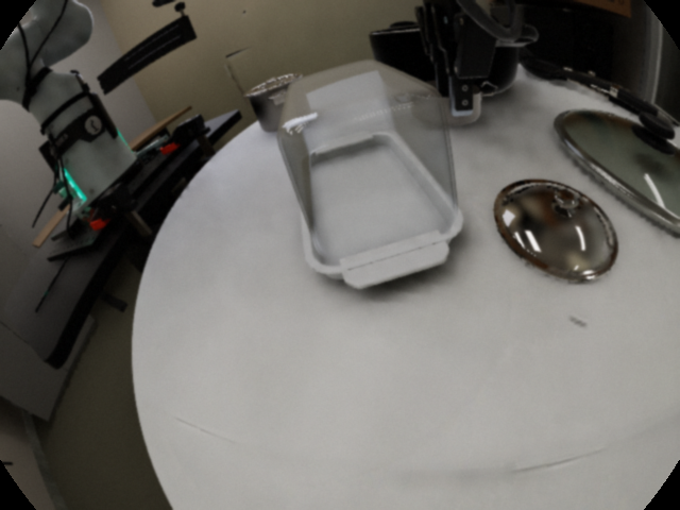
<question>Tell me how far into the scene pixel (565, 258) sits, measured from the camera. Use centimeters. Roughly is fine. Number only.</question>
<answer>12</answer>
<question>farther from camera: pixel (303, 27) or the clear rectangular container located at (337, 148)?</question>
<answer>pixel (303, 27)</answer>
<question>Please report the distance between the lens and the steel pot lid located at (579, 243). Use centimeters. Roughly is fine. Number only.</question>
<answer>11</answer>
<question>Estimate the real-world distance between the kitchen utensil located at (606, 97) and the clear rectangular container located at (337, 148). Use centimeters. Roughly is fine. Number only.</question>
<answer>54</answer>
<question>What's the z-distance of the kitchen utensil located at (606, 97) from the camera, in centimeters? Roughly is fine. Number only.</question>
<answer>25</answer>
